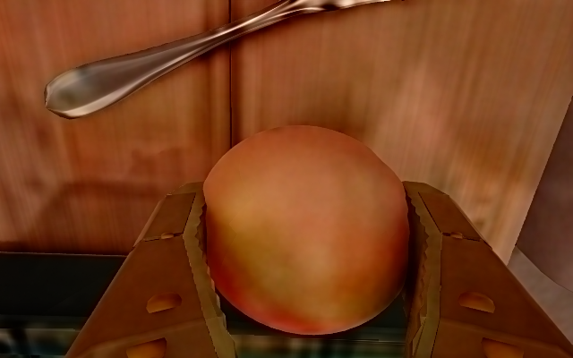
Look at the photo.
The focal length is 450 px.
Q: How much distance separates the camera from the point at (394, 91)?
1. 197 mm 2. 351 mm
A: 1. 197 mm
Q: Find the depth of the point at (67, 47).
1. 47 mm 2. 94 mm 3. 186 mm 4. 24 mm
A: 3. 186 mm
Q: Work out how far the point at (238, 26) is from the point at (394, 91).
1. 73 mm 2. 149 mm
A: 1. 73 mm
